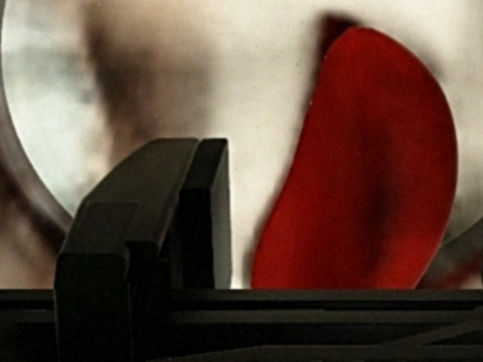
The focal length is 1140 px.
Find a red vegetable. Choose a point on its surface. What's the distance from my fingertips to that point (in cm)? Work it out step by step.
Where the fingertips would meet: at (357, 203), depth ≈ 18.5 cm
Red vegetable: at (373, 127), depth ≈ 18.8 cm
Ahead = object depth - fingertip depth = 18.8 - 18.5 = 0.3 cm
Right of the fingertips ≈ 0.3 cm
Down from the fingertips ≈ -1.2 cm
Total distance = √(ahead² + right² + down²) = √(0.3² + 0.3² + (-1.2)²) = 1.3 cm
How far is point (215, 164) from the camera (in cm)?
16.7
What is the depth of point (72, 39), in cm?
19.1
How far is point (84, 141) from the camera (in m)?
0.200
